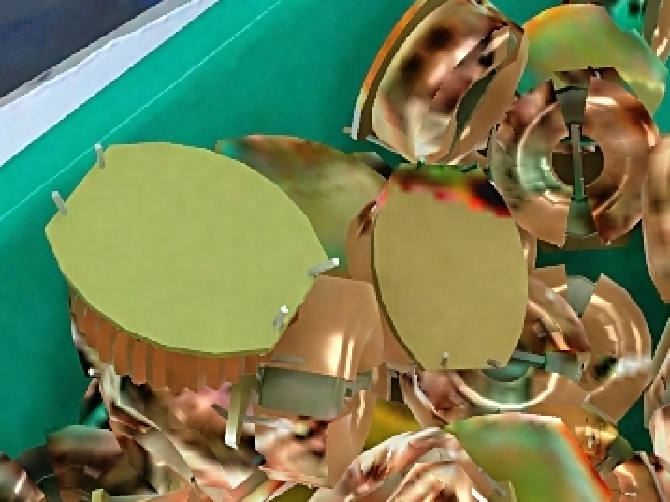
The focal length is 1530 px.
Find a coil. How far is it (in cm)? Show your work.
Pixel: (214, 270)
Edges: (73, 192), (278, 337)
Size in pixels = √((278 - 73)² + (337 - 192)²) = 251 px
True size ≈ 3.3 cm
Depth = focal length · true size / size in pixels = 1530 · 3.3 / 251 = 20.1 cm
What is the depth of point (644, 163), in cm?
26.2
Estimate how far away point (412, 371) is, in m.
0.239
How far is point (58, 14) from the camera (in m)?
0.917
